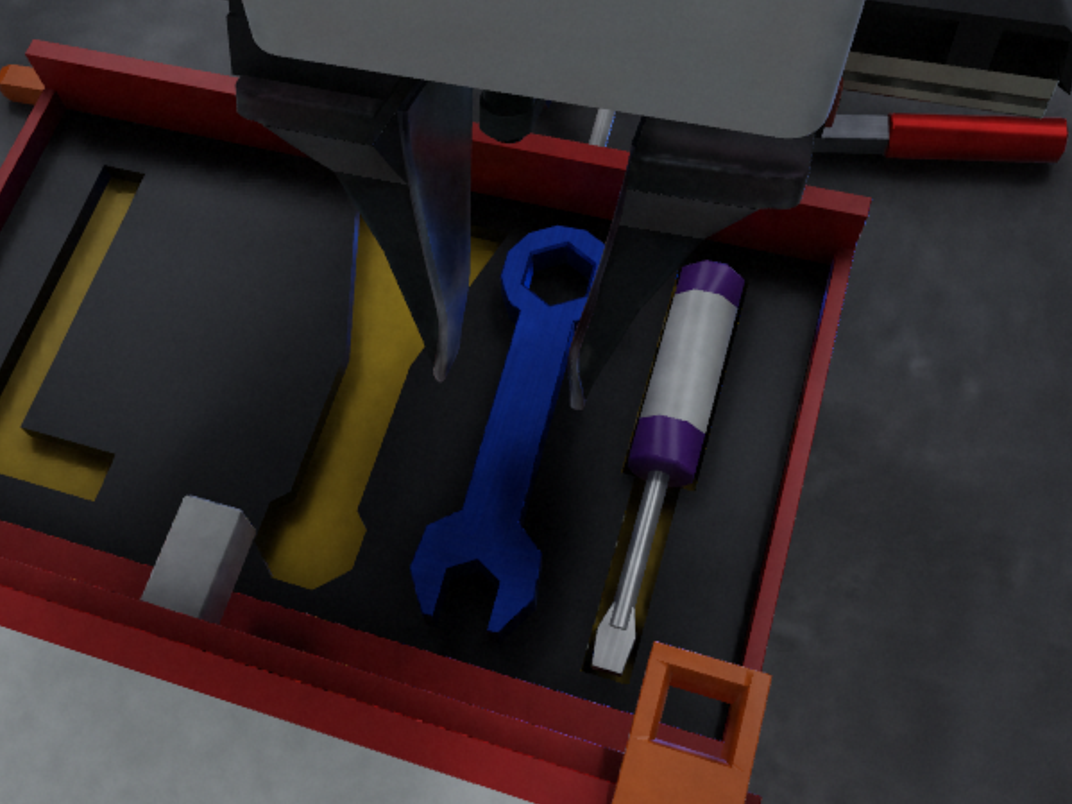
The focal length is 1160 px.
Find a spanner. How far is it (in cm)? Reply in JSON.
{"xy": [462, 539], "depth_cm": 27.2}
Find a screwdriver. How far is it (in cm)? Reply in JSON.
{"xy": [704, 351], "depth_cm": 28.4}
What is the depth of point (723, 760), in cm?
19.0
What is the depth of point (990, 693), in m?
0.317
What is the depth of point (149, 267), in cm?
32.7
